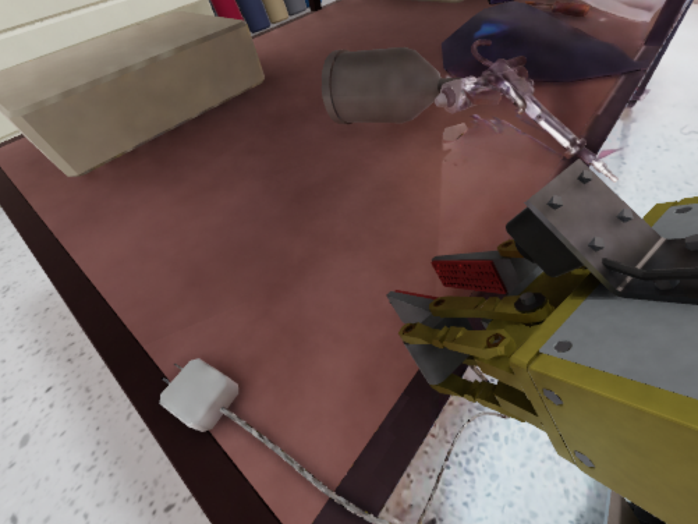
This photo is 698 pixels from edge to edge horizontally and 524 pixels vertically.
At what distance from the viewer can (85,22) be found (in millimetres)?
1439

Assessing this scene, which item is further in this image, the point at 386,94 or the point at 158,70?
the point at 158,70

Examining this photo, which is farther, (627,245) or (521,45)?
(521,45)

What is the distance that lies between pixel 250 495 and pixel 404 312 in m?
0.159

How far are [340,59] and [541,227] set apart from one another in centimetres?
41.3

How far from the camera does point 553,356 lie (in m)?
0.077

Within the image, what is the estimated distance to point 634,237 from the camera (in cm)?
8.6

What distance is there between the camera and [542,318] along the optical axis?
0.331 ft

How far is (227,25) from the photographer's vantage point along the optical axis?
0.571 m

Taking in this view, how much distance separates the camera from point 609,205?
0.294 feet

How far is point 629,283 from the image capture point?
0.080 m

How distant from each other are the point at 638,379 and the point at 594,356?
11 mm

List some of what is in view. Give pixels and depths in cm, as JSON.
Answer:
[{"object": "charger cable", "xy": [238, 420], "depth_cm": 23.2}, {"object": "white charger", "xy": [190, 389], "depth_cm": 23.7}]

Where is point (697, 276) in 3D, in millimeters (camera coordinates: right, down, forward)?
(79, 3, 65)

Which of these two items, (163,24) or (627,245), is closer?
(627,245)

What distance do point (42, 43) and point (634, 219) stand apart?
80.29 inches

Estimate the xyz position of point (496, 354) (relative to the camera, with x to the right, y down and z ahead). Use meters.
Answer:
(0.048, 0.030, 0.097)

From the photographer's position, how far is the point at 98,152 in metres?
0.510
